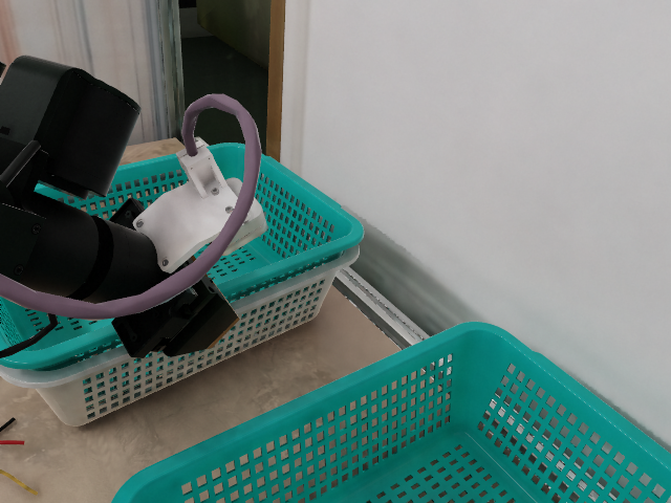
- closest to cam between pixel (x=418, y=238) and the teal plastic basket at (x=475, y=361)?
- the teal plastic basket at (x=475, y=361)
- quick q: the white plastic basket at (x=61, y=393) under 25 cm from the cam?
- no
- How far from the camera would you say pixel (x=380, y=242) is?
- approximately 79.4 cm
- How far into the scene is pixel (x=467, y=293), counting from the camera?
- approximately 67.6 cm
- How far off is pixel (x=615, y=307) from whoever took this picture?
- approximately 51.9 cm
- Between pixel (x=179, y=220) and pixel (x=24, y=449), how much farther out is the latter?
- approximately 10.6 cm
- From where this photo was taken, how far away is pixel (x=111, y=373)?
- approximately 47.7 cm
